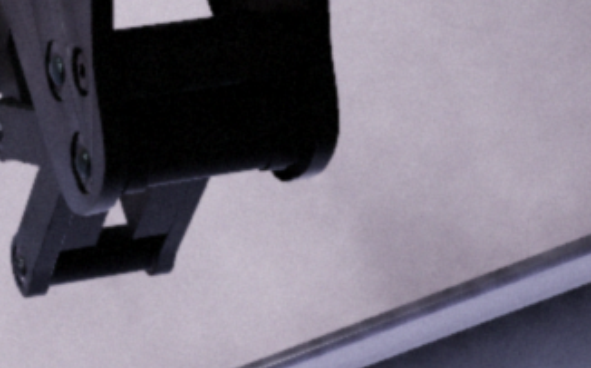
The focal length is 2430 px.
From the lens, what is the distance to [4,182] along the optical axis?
370mm

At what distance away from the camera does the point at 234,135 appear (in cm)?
24.1

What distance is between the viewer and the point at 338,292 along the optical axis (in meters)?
0.334

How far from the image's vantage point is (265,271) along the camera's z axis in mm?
341

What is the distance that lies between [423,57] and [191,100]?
108mm

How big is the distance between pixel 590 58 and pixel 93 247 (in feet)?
0.310

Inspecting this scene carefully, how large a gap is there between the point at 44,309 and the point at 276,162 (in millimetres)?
114

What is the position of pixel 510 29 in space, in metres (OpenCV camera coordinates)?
(0.031, -0.022, 0.352)

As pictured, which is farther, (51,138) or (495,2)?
(495,2)

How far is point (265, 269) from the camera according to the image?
34.1cm

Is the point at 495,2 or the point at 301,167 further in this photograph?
the point at 495,2

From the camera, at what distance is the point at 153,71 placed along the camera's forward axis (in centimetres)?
23.4

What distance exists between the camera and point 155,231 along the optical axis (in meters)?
0.275

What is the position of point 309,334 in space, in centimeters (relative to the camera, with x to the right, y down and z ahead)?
(0.2, 2.0, 33.1)

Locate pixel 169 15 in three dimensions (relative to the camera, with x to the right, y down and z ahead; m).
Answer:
(-0.020, -0.026, 0.379)

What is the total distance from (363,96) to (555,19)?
30 millimetres

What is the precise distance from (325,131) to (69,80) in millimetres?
26

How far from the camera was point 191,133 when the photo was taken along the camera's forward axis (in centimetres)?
24.0

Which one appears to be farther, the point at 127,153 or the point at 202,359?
the point at 202,359

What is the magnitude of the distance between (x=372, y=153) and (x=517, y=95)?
2.2 cm

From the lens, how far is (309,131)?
242 millimetres
